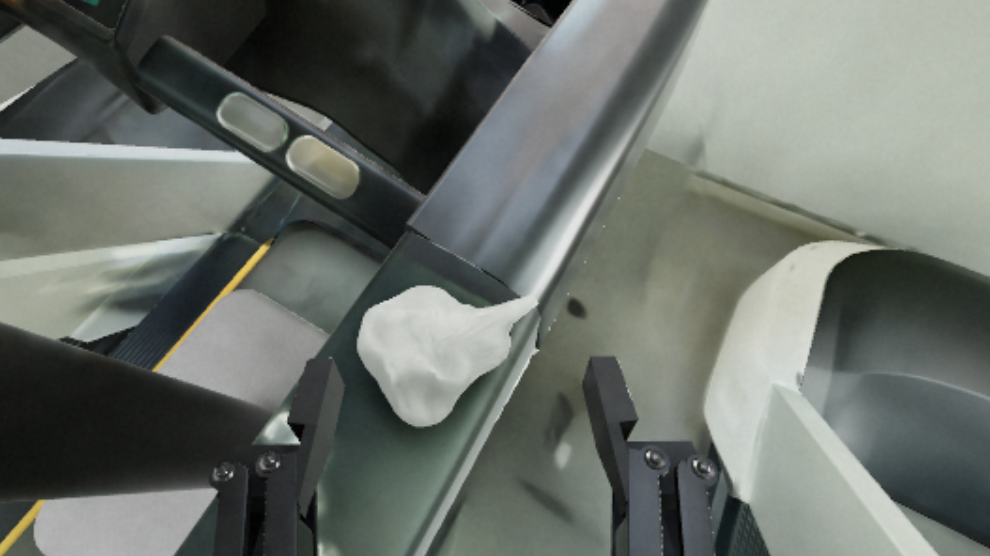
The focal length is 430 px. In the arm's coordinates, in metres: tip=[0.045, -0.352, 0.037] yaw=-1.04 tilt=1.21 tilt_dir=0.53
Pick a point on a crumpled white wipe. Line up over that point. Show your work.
Crumpled white wipe: pixel (416, 369)
Spot straight below the gripper: (462, 401)
Gap right in the image ≈ -0.016 m
Gap up in the image ≈ 0.007 m
Image right, in the arm's axes = (cos(yaw), sin(yaw)) = (cos(-1.04), sin(-1.04)) = (0.506, -0.862)
Image up, in the arm's axes = (-sin(yaw), cos(yaw)) = (0.862, 0.506)
Move = gap right × image right + gap up × image up = -0.016 × (0.506, -0.862) + 0.007 × (0.862, 0.506) = (-0.002, 0.017) m
Target = tip + move = (0.045, -0.352) + (-0.002, 0.017) = (0.043, -0.335) m
Distance to move = √((-0.002)² + 0.017²) = 0.017 m
Already lined up (within 0.02 m)? 0.017 < 0.02, so yes
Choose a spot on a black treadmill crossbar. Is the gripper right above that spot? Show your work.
Black treadmill crossbar: pixel (226, 94)
Spot straight below the gripper: (462, 401)
Gap right in the image ≈ -0.152 m
Gap up in the image ≈ 0.194 m
Image right, in the arm's axes = (cos(yaw), sin(yaw)) = (cos(-1.04), sin(-1.04)) = (0.506, -0.862)
Image up, in the arm's axes = (-sin(yaw), cos(yaw)) = (0.862, 0.506)
Move = gap right × image right + gap up × image up = -0.152 × (0.506, -0.862) + 0.194 × (0.862, 0.506) = (0.090, 0.229) m
Target = tip + move = (0.045, -0.352) + (0.090, 0.229) = (0.135, -0.123) m
Distance to move = √(0.090² + 0.229²) = 0.246 m
Lined up (within 0.02 m)? 0.246 ≥ 0.02, so no
